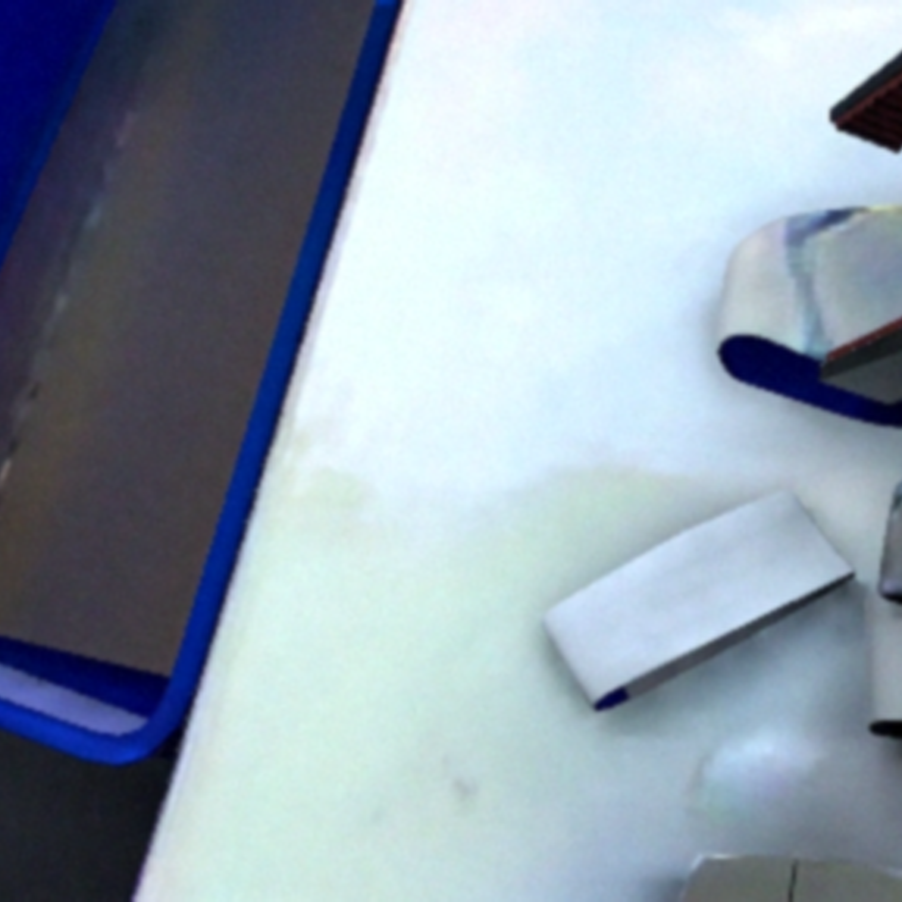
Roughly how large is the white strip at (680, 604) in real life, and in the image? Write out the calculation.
Real size ~ 8.4 cm
Opposite edges: (567, 667), (819, 527)
Size in the image = sqrt((819 - 567)**2 + (667 - 527)**2) = 288 px
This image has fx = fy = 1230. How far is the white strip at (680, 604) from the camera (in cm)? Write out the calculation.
Distance = focal length * real size / size in the image = 1230 * 8.4 / 288 = 35.9 cm
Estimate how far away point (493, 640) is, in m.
0.389
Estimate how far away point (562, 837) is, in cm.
35.9
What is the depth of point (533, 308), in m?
0.428
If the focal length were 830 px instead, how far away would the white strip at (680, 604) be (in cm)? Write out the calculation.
Distance = focal length * real size / size in the image = 830 * 8.4 / 288 = 24.2 cm
